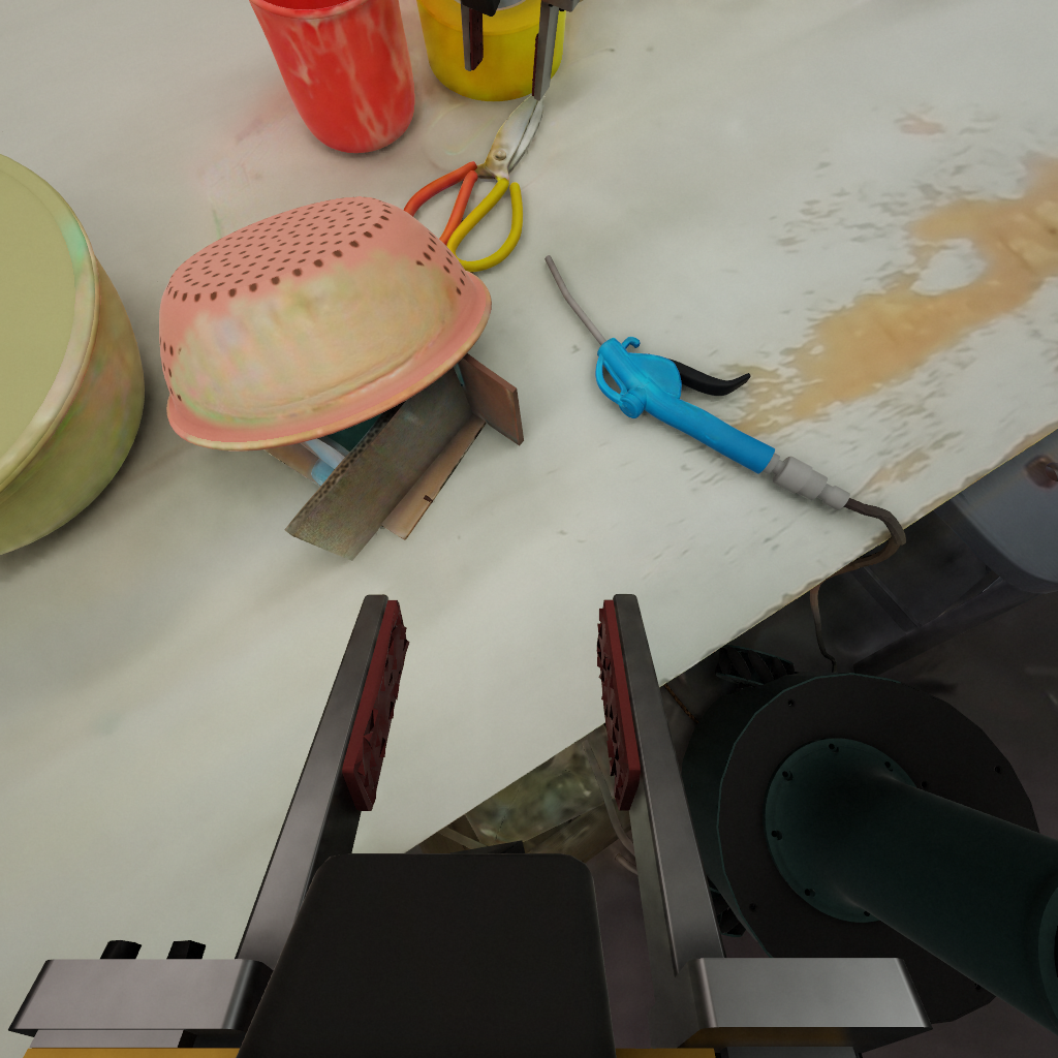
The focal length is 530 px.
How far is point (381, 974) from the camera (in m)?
0.036
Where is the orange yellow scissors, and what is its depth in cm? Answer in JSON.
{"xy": [500, 162], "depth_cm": 47.4}
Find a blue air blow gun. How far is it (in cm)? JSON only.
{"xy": [638, 371], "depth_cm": 40.7}
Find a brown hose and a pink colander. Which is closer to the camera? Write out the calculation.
Brown hose: pixel (890, 522), depth ≈ 37.5 cm
Pink colander: pixel (392, 298), depth ≈ 29.5 cm
Compare the depths: 29.5 < 37.5
Closer: pink colander
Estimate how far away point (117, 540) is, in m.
0.395
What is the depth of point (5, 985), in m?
0.325
